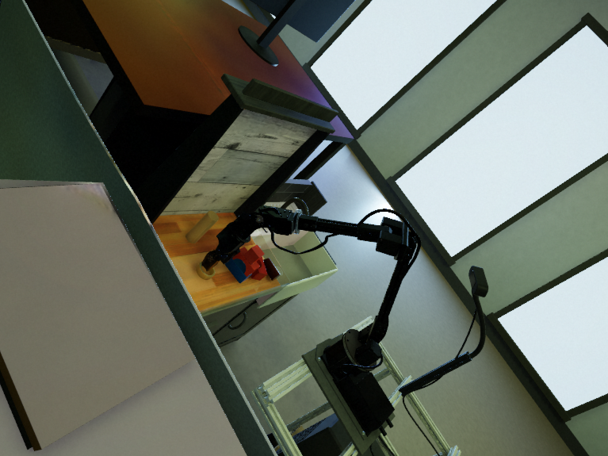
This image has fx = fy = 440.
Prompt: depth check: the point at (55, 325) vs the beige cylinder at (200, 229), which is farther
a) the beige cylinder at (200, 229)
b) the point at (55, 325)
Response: a

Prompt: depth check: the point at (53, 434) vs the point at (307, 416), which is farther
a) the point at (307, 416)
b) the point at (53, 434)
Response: a

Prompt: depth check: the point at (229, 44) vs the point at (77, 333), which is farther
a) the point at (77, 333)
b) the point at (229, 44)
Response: b

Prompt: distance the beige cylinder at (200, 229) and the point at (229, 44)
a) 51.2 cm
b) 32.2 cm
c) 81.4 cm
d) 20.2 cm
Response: c

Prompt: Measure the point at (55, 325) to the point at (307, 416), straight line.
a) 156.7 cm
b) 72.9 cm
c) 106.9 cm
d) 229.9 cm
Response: c

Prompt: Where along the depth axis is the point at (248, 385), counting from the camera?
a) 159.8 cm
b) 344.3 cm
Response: a

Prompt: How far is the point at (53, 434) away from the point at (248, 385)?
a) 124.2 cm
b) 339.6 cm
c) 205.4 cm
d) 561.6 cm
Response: a

